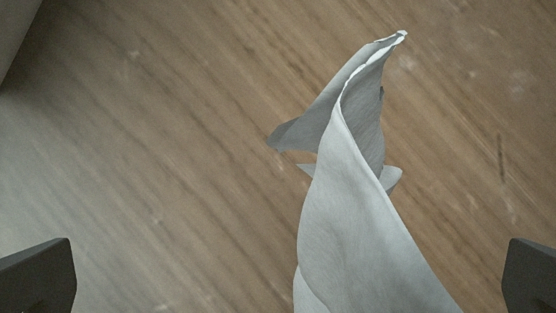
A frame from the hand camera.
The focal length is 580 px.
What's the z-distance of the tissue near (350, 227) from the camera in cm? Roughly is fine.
9
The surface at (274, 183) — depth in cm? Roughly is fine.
22
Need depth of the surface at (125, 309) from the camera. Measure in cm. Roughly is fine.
20
